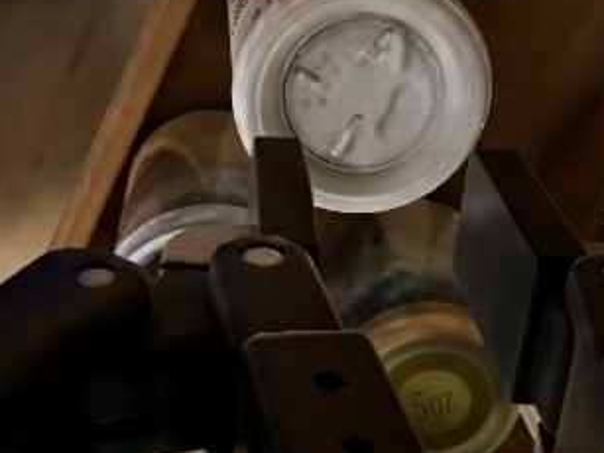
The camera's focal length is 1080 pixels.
<question>depth of pixel <201, 107>
Answer in a sentence.</question>
<answer>That's 0.318 m.</answer>
<question>Tell me if pixel <191, 444> is beyond 0.25 m from the camera. (Y/N)</question>
<answer>N.</answer>
<question>From where the camera stands, is the white shaker can at <408, 121> or pixel <172, 71> closer? Answer in a sentence.</question>
<answer>The white shaker can at <408, 121> sits closer.</answer>
<question>Between pixel <67, 119> and pixel <172, 166>, which is further from where the shot was taken? Answer in a sentence.</question>
<answer>Pixel <67, 119> sits farther back.</answer>
<question>Between pixel <443, 406> and the white shaker can at <408, 121>, what's the distance? Tell me briefly.</question>
<answer>About 0.095 m apart.</answer>
<question>Not the pixel distance, the real one: how far is pixel <67, 119> from pixel <201, 107>? Tell me briefly.</question>
<answer>Straight line: 0.043 m.</answer>
<question>Find the distance between pixel <353, 278> and pixel <172, 166>. Tell me briefly.</question>
<answer>Somewhere around 0.058 m.</answer>
<question>Along the viewing direction, how far away is pixel <353, 278>? Answer in a sentence.</question>
<answer>I'd say 0.294 m.</answer>
